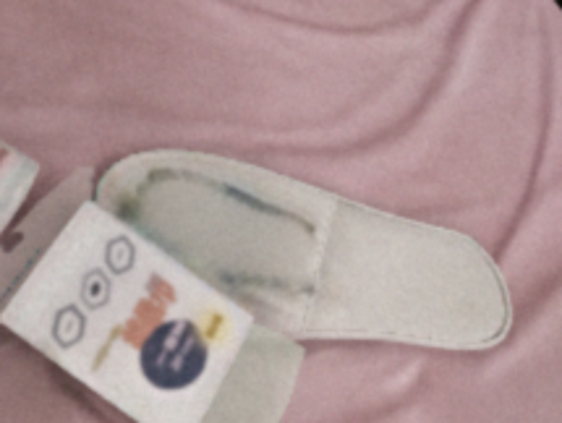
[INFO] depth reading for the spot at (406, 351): 30 cm
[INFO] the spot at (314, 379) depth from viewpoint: 26 cm
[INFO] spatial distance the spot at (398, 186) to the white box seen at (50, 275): 25 cm
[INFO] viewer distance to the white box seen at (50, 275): 19 cm
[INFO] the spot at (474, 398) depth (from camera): 31 cm
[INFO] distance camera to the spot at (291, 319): 26 cm
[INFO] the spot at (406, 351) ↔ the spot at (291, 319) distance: 8 cm
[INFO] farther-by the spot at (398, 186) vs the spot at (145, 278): 15 cm
